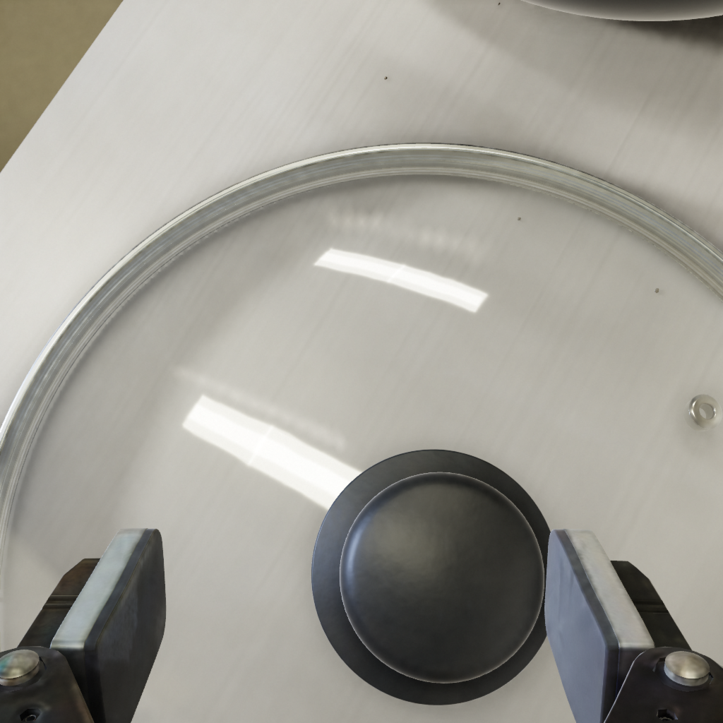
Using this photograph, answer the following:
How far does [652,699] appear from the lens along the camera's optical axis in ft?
0.34

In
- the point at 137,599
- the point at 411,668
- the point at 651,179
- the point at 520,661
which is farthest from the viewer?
the point at 651,179

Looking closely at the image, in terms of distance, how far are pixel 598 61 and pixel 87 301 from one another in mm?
175

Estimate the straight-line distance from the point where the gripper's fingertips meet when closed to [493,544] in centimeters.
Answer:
3.8

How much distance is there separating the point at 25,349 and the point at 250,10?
0.426 feet

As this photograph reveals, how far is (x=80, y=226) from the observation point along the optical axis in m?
0.27

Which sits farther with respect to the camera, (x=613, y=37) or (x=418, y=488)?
(x=613, y=37)

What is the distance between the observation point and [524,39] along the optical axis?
0.910 ft

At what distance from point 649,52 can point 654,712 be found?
0.23 m

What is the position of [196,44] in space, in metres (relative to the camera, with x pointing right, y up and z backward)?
(-0.053, 0.102, -0.278)

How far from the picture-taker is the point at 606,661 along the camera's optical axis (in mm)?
117

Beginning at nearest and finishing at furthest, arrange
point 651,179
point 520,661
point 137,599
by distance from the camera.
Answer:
point 137,599, point 520,661, point 651,179

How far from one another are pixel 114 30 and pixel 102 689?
226 mm

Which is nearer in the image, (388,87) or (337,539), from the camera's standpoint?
(337,539)

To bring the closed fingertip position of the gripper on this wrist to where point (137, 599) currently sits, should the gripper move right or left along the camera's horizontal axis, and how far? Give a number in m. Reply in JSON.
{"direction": "left", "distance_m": 0.034}

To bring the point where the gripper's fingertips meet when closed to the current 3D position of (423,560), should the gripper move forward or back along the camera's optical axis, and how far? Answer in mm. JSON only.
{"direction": "forward", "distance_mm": 21}

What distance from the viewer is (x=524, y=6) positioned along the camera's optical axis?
28.0cm

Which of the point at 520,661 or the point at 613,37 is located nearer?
the point at 520,661

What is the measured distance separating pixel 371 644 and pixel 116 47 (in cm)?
20.4

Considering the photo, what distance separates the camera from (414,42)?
0.911 ft

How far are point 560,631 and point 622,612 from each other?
0.074 ft

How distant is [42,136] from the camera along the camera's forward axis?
27.2cm

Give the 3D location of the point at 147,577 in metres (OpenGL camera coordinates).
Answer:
(-0.035, -0.036, -0.143)

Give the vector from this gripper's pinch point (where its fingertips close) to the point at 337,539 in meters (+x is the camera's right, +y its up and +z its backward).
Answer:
(-0.004, -0.007, -0.046)

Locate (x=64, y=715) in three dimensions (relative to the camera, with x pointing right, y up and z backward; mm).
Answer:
(-35, -42, -101)

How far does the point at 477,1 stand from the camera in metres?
0.28

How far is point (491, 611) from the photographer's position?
0.18m
